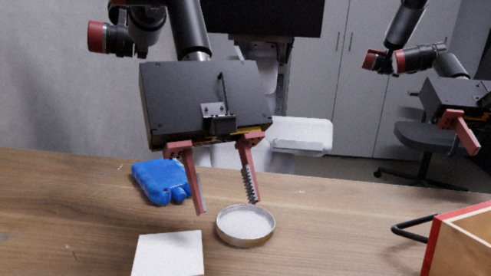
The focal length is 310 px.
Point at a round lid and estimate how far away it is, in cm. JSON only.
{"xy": [230, 224], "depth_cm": 45.7}
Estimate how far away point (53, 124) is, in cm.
115.6
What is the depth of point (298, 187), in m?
0.57
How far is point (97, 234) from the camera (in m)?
0.43
